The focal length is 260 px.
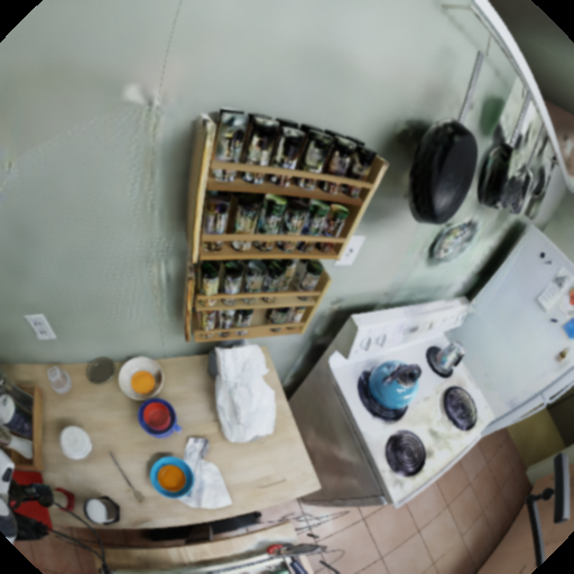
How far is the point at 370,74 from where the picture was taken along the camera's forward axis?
371mm

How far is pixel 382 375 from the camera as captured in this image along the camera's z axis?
2.755ft

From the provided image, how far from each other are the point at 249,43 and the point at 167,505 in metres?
1.01

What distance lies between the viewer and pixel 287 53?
0.31 metres

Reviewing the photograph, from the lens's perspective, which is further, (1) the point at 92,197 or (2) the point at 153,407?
(2) the point at 153,407

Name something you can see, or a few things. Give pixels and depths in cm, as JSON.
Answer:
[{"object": "spice rack jar", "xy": [260, 145], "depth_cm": 34.1}, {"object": "white cloth", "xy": [241, 417], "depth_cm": 61.3}, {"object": "white bowl", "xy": [132, 363], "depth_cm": 69.1}]

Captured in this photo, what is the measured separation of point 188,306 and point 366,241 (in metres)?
0.52

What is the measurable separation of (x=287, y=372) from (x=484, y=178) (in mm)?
1163

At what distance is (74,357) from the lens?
0.62m

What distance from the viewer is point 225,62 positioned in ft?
0.96

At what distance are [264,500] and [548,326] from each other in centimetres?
143.5

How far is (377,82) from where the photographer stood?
1.268 feet

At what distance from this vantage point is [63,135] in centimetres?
25.9

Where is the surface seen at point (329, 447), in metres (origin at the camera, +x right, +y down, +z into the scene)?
(0.178, 0.683, 0.947)

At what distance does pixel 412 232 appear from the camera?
2.584 ft

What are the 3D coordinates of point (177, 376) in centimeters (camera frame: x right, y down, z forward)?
(-35.0, 28.5, 74.8)

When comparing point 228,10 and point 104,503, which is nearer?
point 228,10
